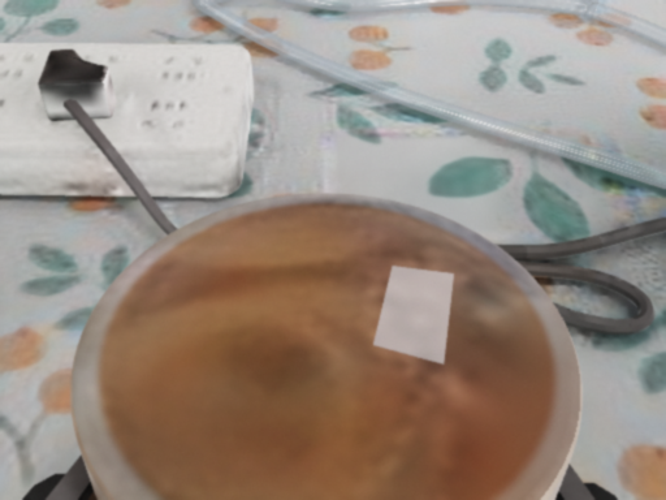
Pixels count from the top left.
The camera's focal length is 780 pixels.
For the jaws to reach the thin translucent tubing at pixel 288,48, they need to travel 2 centimeters to the left, 12 centimeters up and 29 centimeters forward.
